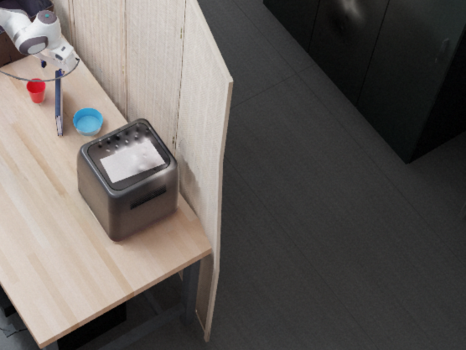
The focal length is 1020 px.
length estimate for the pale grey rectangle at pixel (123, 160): 0.20 m
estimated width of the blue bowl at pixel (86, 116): 0.12 m
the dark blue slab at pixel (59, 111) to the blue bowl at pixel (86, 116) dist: 0.19 m
